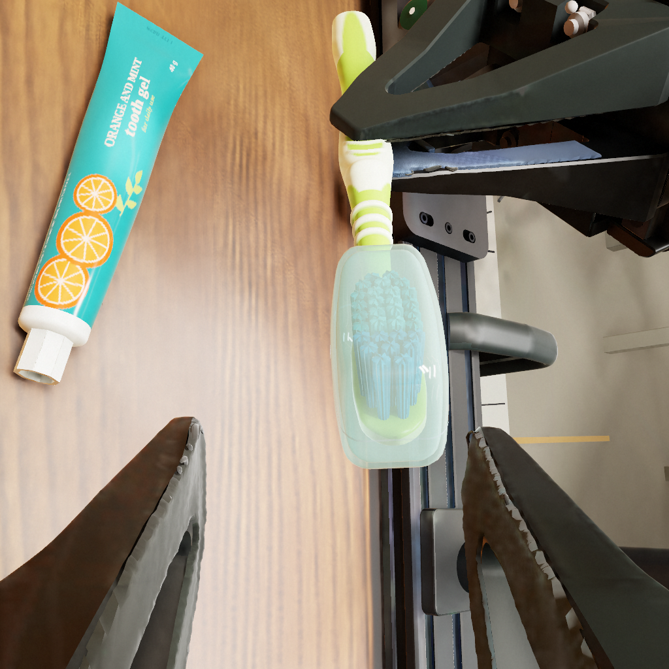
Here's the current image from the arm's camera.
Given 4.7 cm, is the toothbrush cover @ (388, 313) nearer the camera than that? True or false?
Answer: False
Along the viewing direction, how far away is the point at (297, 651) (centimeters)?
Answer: ~28.7 cm
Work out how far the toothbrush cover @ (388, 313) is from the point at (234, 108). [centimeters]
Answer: ~22.7 cm
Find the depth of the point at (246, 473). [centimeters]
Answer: ~28.3 cm
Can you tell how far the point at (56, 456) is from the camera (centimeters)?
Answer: ~23.1 cm
